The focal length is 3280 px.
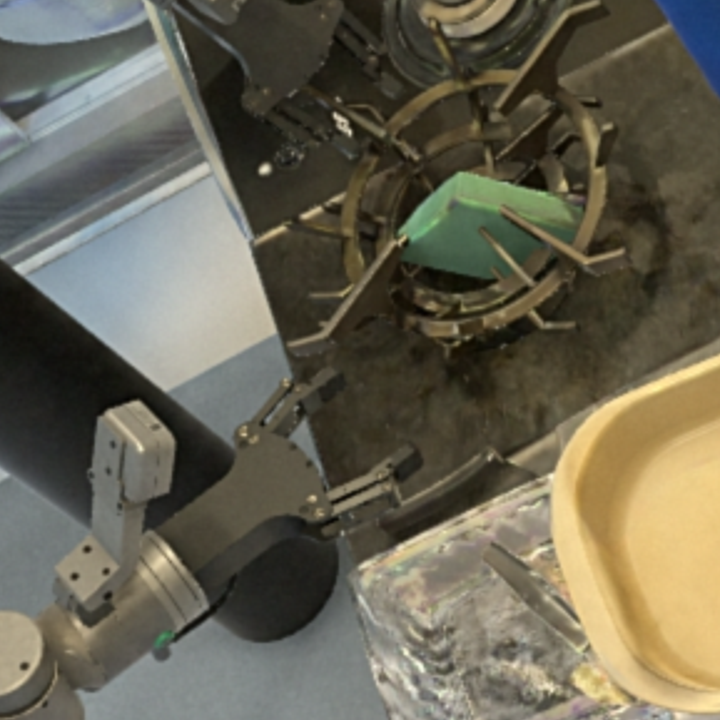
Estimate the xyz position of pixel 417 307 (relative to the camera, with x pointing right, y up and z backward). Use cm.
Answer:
(3.8, 3.5, -217.6)

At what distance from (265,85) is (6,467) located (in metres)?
0.612

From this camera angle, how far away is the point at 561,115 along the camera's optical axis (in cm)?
210.7

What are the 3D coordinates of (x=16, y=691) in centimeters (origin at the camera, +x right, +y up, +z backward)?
(-19.3, -18.6, -184.3)

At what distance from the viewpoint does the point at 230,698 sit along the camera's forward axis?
2901 mm

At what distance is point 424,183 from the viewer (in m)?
2.167

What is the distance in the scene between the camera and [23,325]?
8.107 ft

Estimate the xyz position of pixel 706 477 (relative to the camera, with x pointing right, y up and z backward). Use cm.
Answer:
(21.2, -7.2, -200.3)

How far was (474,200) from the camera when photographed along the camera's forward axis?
2050mm

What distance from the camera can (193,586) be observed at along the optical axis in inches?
74.28

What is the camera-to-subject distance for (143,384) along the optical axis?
2637 mm

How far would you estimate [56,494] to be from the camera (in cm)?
262.1

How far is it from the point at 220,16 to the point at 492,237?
240 mm

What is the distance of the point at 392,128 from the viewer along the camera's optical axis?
2.133 m
